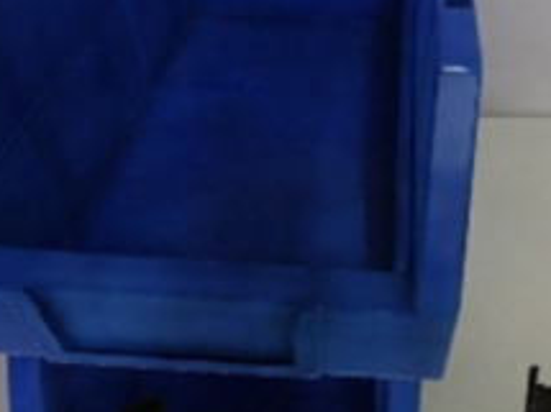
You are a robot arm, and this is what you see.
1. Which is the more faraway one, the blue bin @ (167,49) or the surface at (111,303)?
the blue bin @ (167,49)
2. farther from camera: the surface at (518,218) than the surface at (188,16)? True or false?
true
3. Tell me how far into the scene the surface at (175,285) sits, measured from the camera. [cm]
16.8 cm
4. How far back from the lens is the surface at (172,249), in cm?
24.6 cm
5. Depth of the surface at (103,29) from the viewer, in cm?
25.8 cm
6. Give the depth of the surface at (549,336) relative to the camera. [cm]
45.3 cm
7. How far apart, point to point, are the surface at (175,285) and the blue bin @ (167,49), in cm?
19.2 cm
